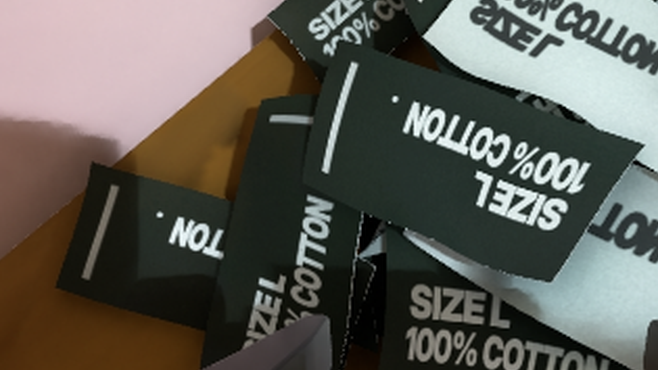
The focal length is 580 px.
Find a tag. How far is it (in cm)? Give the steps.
Pixel: (166, 247)
Endpoints: (129, 311), (165, 182)
Apparent size = sqrt((165 - 129)^2 + (311 - 182)^2) = 134 px
Real size ≈ 4.4 cm
Depth = focal length * real size / apparent size = 580 * 4.4 / 134 = 19.0 cm
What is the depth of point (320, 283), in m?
0.167
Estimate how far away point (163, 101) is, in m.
0.216
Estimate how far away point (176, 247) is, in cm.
18.7
